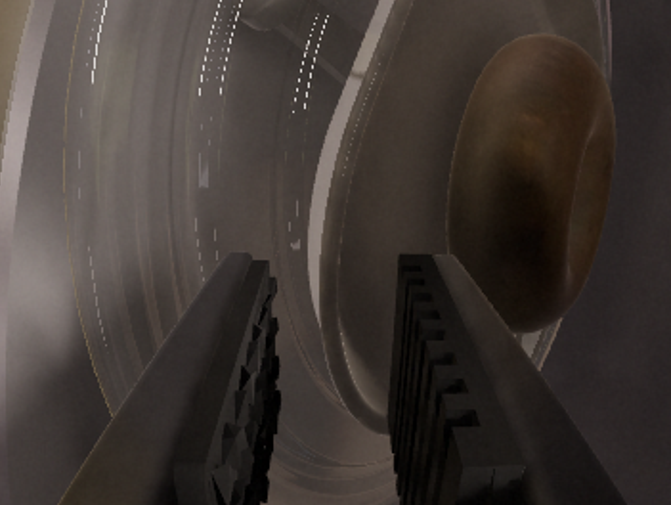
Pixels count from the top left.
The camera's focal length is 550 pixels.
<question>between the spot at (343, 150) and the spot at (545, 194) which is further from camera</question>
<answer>The spot at (545, 194)</answer>
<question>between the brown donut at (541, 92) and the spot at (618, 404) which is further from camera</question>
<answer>The spot at (618, 404)</answer>
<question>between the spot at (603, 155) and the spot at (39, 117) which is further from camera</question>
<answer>The spot at (603, 155)</answer>
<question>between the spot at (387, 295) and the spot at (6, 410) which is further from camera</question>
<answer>The spot at (387, 295)</answer>
